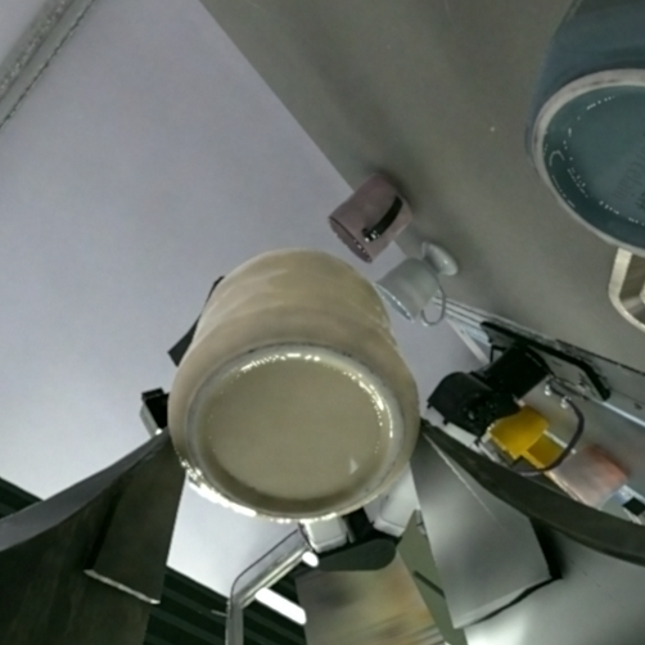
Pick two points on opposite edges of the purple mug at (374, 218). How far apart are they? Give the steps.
Physical size ≈ 8.1 cm
Edges: (350, 194), (394, 238)
Size in the image = √((394 - 350)² + (238 - 194)²) = 62 px
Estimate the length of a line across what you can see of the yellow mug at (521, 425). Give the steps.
Physical size ≈ 11.0 cm
Edges: (501, 446), (536, 411)
Size in the image = √((536 - 501)² + (446 - 411)²) = 49 px
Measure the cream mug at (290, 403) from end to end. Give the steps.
Physical size ≈ 10.0 cm
Edges: (235, 270), (337, 516)
Size in the image = √((337 - 235)² + (516 - 270)²) = 266 px
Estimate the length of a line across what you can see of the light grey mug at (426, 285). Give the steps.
Physical size ≈ 11.2 cm
Edges: (396, 310), (455, 263)
Size in the image = √((455 - 396)² + (310 - 263)²) = 75 px
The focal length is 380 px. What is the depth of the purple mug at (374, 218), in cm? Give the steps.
Depth = focal length · physical size / size in the image = 380 · 8.1 / 62 = 49.6 cm
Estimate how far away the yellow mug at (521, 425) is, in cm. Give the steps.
Depth = focal length · physical size / size in the image = 380 · 11.0 / 49 = 85.3 cm
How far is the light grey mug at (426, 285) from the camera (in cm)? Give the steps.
Depth = focal length · physical size / size in the image = 380 · 11.2 / 75 = 56.7 cm
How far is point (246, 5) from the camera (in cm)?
43.6
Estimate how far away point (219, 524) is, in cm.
96.8
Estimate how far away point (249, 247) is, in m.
0.73
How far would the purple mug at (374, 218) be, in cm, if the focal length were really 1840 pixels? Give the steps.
Depth = focal length · physical size / size in the image = 1840 · 8.1 / 62 = 240.4 cm
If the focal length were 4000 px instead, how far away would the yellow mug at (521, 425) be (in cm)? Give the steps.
Depth = focal length · physical size / size in the image = 4000 · 11.0 / 49 = 898.0 cm
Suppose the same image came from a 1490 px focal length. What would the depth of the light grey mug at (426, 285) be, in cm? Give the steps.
Depth = focal length · physical size / size in the image = 1490 · 11.2 / 75 = 222.5 cm
